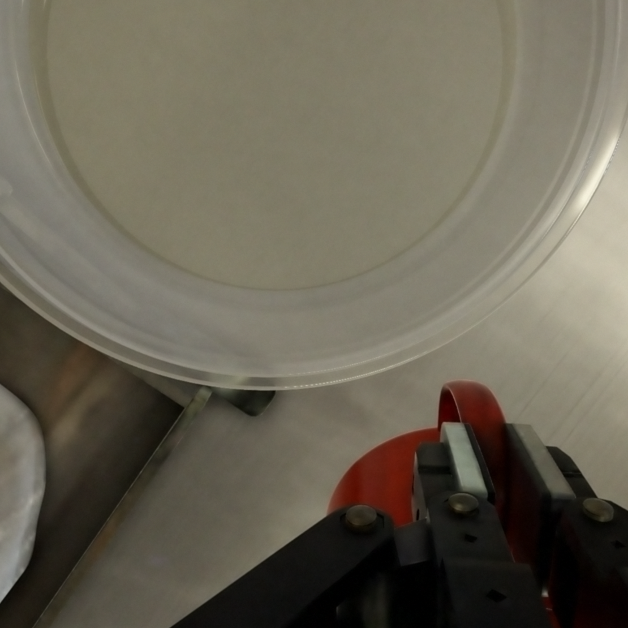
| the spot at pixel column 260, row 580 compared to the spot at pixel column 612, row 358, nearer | spot at pixel column 260, row 580 |
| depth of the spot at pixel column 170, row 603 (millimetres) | 349 |
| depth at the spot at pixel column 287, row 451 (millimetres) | 336 |
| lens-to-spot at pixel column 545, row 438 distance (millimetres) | 334 |
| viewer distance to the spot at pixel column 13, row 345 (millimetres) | 322 |
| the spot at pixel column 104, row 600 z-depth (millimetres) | 349 |
